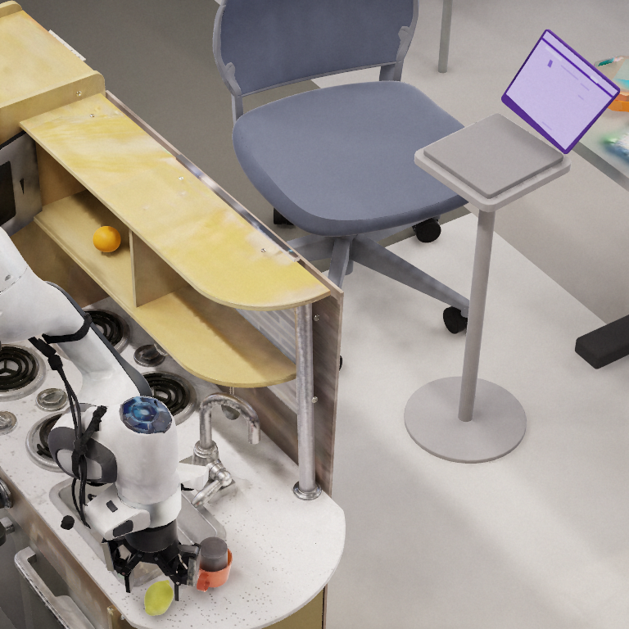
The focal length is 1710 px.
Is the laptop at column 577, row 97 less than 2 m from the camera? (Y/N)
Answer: N
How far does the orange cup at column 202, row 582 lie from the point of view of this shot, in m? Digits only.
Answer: 2.5
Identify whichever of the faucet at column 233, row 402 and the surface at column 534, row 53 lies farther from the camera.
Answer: surface at column 534, row 53
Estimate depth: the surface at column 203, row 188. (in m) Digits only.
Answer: 2.6
